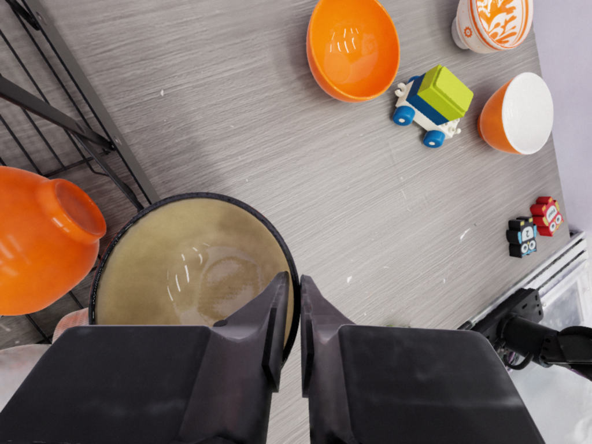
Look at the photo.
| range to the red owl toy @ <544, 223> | 17.6 in. |
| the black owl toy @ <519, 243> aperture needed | 2.1 in. |
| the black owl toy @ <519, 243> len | 3.1 in. |
